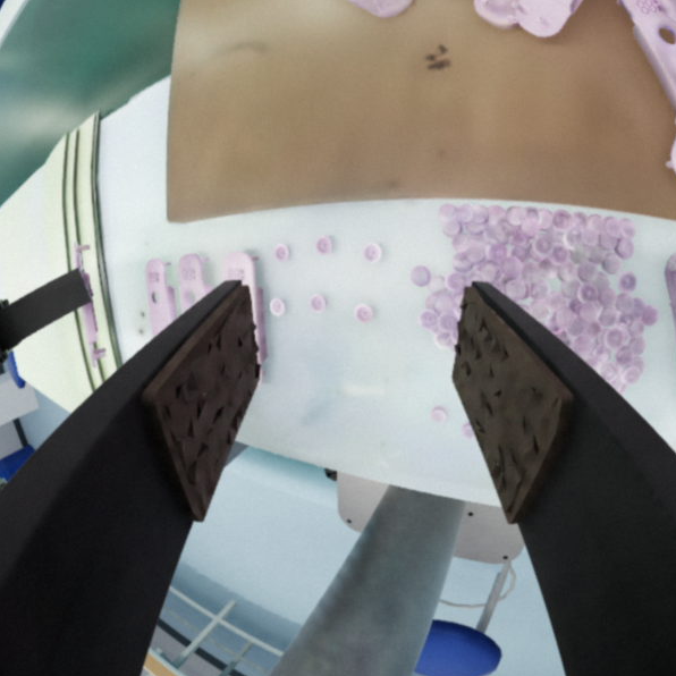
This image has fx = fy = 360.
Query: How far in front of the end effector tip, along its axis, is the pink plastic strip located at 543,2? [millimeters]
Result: Looks like 85 mm.
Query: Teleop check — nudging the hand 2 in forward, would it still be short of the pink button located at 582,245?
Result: yes
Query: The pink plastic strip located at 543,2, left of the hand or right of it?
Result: Right, judging by the image.
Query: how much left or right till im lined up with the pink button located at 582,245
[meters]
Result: Around 0.11 m to the right.
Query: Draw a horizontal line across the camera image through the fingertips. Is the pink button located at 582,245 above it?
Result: Yes.
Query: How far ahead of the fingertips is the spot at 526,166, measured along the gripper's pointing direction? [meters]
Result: That'd be 0.09 m.
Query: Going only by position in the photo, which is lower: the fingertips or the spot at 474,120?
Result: In the photo, the fingertips appear lower than the spot at 474,120.
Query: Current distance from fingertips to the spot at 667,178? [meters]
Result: I estimate 0.18 m.
